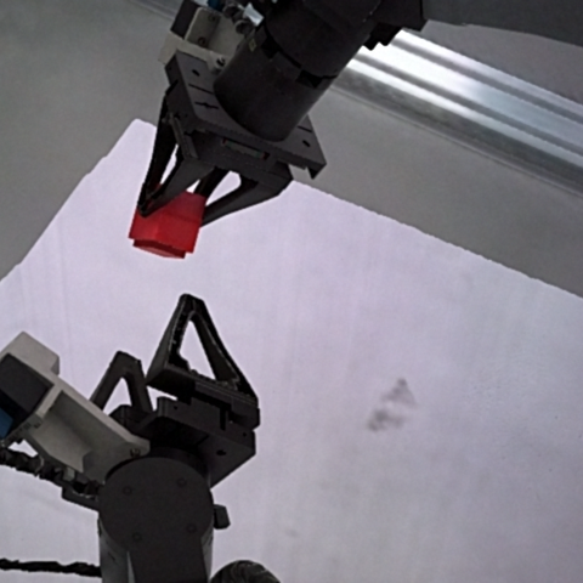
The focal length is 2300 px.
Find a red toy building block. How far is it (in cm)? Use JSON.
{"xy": [156, 236], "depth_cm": 143.0}
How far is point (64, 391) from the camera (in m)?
1.21
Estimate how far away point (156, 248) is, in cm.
143.4
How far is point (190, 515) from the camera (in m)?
1.12
